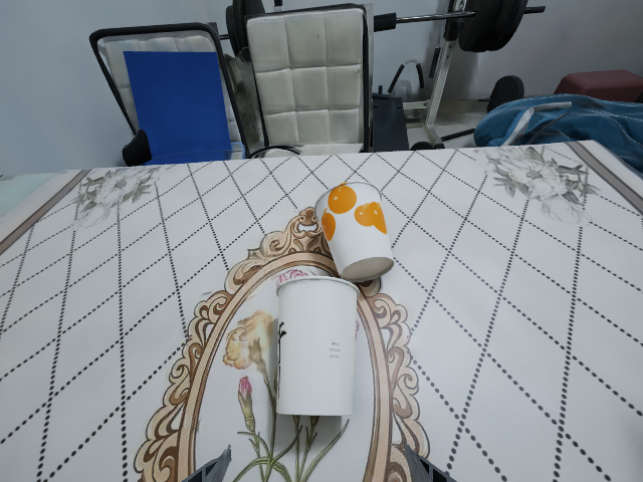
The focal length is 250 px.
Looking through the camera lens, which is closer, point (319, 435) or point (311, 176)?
point (319, 435)

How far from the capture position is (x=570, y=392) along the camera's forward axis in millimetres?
195

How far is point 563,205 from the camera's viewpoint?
0.322 m

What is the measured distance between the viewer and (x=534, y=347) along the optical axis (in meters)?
0.216

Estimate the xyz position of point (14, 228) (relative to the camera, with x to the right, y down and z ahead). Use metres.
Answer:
(-0.449, -0.018, 0.365)

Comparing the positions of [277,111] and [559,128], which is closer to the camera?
[277,111]

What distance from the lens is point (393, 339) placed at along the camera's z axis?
228mm

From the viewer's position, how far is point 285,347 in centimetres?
17.8

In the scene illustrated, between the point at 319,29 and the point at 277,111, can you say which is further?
the point at 277,111

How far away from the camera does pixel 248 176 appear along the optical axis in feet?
1.337

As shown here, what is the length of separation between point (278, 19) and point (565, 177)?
0.916 metres

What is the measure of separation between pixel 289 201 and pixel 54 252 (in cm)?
31.7

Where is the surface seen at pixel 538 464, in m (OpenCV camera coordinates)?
(0.147, 0.152, 0.170)

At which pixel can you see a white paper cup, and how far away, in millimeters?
(314, 306), 183 millimeters

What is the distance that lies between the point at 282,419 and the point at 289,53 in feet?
3.381

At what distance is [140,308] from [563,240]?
1.567 ft

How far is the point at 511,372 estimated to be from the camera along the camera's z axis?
0.206 metres

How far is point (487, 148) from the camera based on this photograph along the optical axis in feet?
1.361
